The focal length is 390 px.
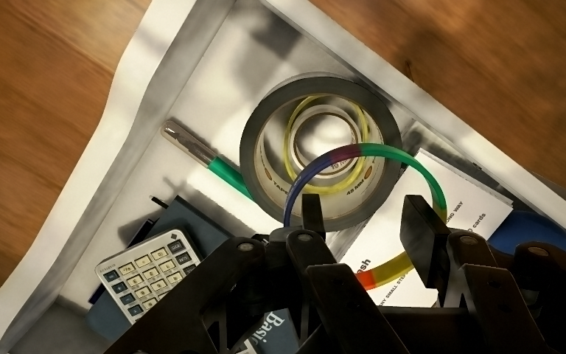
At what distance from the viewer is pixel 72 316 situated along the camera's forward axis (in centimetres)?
33.2

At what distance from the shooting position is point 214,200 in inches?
11.83

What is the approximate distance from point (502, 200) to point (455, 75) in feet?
1.847

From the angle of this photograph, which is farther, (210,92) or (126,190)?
(126,190)

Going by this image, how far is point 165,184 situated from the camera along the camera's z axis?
0.297 metres

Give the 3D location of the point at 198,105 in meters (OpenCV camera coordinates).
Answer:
(-0.060, -0.050, 0.278)

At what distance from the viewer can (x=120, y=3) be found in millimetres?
717

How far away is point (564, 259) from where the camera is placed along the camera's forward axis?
0.112 m

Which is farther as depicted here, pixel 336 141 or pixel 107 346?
pixel 107 346

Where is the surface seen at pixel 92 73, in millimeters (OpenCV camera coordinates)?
(-369, -201, 758)

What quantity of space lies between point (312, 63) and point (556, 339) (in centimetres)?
20.6

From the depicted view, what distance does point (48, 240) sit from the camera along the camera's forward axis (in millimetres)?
233

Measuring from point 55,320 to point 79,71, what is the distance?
582 millimetres

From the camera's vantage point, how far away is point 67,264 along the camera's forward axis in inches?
11.06

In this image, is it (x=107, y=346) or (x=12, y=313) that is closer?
(x=12, y=313)

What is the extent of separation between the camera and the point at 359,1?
0.710 meters

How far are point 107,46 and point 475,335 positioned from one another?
80.6cm
